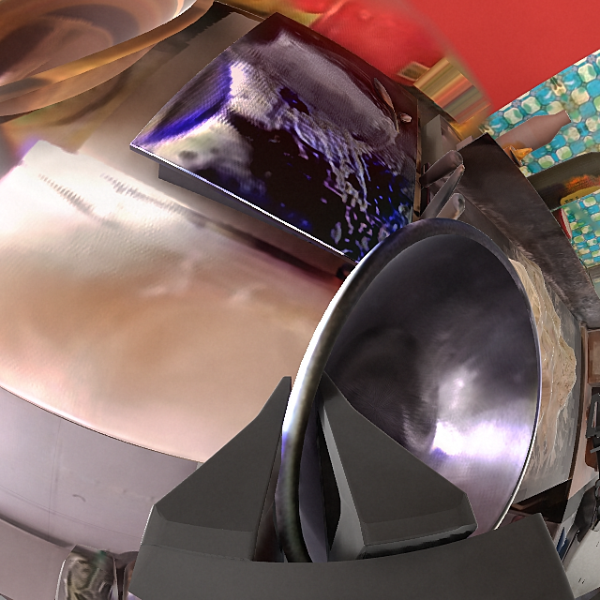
Input: What's the depth of the dark cooktop near (306, 162) in this frame, in centimetres? Answer in JSON.
Output: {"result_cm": 28.1}
Input: What's the depth of the point at (428, 100) in this frame, in centimetres? Answer in JSON.
Output: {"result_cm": 47.8}
Input: What's the depth of the point at (575, 188) in this frame, in centimetres? Answer in JSON.
Output: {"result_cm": 36.0}
Input: What's the depth of the point at (375, 200) in this frame, in centimetres? Answer in JSON.
Output: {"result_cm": 31.2}
Input: What's the depth of the point at (331, 172) in this frame, in centimetres? Answer in JSON.
Output: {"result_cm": 29.2}
Input: What's the depth of the point at (312, 379) in this frame, in centimetres? Answer in JSON.
Output: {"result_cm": 7.6}
